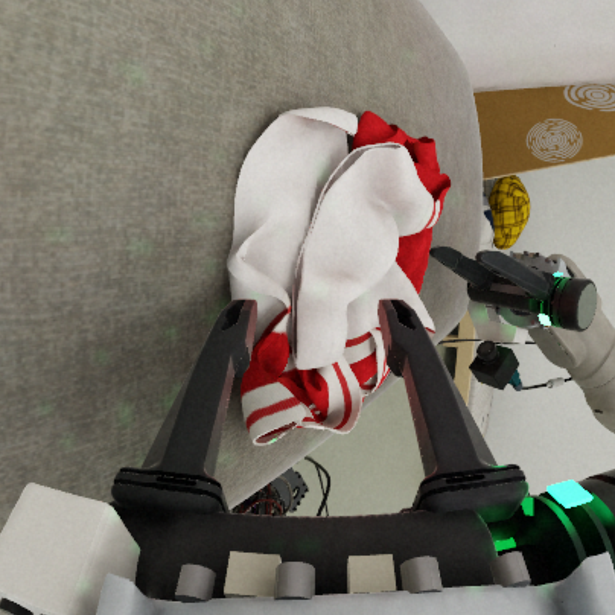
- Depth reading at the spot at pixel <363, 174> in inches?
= 8.0
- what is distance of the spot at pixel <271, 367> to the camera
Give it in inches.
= 6.9
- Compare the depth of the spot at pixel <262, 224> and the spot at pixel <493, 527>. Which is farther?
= spot at pixel <262, 224>
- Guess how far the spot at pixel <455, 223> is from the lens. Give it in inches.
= 18.3
